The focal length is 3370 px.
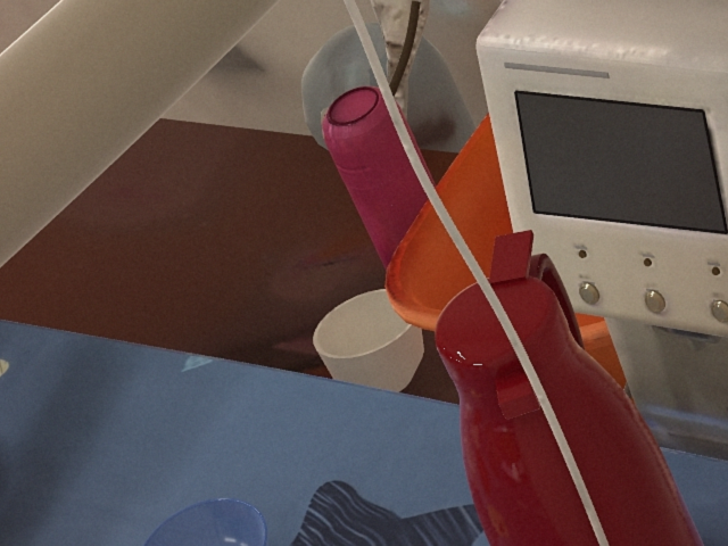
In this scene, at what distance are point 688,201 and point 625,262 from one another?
0.082m

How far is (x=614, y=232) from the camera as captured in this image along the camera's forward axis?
2273 millimetres

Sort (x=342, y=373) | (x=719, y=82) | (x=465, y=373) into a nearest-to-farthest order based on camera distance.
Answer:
(x=465, y=373), (x=719, y=82), (x=342, y=373)

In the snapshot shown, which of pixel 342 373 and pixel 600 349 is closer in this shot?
pixel 600 349

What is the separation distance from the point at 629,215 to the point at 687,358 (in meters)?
0.194

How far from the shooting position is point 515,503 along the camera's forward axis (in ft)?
6.794

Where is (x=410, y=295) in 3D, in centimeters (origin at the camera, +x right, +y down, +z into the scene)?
(3.6, 1.7, 262.7)

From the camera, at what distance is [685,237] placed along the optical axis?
7.339ft

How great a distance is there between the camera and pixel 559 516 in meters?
2.068

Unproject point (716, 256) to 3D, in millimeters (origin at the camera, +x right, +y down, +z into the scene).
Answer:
(233, -11, 2229)

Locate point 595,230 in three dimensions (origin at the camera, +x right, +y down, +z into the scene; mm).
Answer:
(157, -29, 2283)

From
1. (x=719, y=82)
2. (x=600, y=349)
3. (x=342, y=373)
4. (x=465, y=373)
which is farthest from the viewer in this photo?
(x=342, y=373)

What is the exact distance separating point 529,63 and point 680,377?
30.9cm

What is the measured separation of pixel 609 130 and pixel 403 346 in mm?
518

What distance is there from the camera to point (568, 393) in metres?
2.043

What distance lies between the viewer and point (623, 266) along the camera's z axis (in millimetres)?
2283

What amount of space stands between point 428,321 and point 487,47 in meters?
0.385

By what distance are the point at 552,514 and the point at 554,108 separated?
1.040 ft

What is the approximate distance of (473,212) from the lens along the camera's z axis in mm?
2711

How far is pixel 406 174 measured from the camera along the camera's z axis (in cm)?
270.2

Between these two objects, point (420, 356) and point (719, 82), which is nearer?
point (719, 82)

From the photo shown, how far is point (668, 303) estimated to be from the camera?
227.5cm

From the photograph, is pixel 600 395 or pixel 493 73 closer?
pixel 600 395
